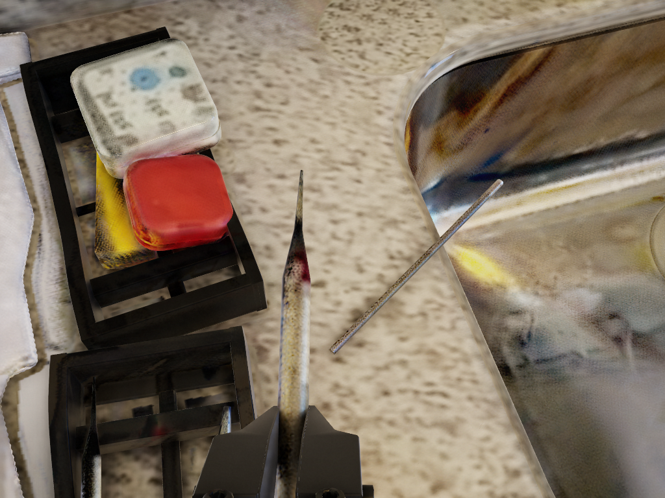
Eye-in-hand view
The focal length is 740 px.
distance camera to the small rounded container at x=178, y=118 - 36.8 centimetres
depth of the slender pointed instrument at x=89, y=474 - 30.5 centimetres
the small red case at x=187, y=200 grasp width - 4.9 centimetres
